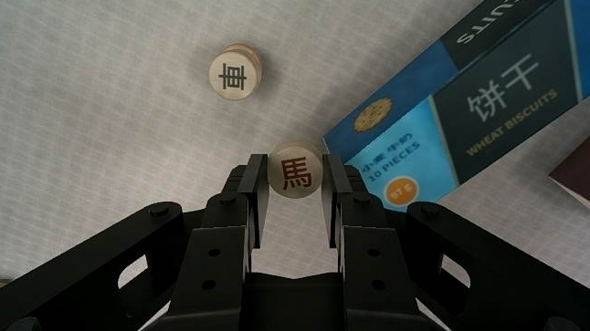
> Is the gap between the camera and pixel 433,88 smaller than 30 cm?
yes
> From this vantage point, how far off is pixel 437,56?
16.8 cm
> Do you think pixel 34,281 or pixel 279,159 is closer to the camera?
pixel 34,281
> Tell me whether pixel 522,101 is closer to the camera than pixel 43,286.
no
> What is the Euclidean distance between pixel 433,88 and pixel 34,281?
15.6 cm
> What's the depth of pixel 500,29 in this frame?
14.3 cm
> How far does pixel 522,101 sit from pixel 279,159?
11.7 cm
